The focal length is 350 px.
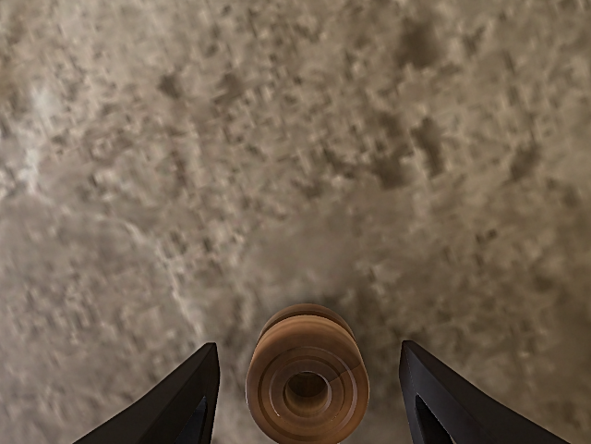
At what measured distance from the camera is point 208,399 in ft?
0.31

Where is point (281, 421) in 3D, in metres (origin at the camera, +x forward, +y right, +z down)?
(0.093, -0.004, 0.054)

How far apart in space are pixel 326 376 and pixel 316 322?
0.01 m

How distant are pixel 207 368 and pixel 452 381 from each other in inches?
2.40

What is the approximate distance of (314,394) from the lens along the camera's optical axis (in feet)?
0.33

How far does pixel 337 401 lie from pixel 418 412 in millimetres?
21

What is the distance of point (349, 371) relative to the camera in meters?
0.09

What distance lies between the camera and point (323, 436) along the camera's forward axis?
0.305ft

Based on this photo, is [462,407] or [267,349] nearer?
[462,407]

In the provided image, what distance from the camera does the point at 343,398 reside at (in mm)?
91

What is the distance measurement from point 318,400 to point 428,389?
1.23 inches

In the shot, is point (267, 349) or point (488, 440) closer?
point (488, 440)

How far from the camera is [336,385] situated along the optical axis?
9.1 centimetres

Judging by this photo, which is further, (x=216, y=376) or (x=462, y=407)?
(x=216, y=376)

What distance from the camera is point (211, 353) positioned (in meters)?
0.10

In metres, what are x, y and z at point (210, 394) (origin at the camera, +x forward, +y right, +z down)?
(0.096, -0.024, 0.048)

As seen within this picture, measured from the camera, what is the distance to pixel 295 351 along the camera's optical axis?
0.09 metres
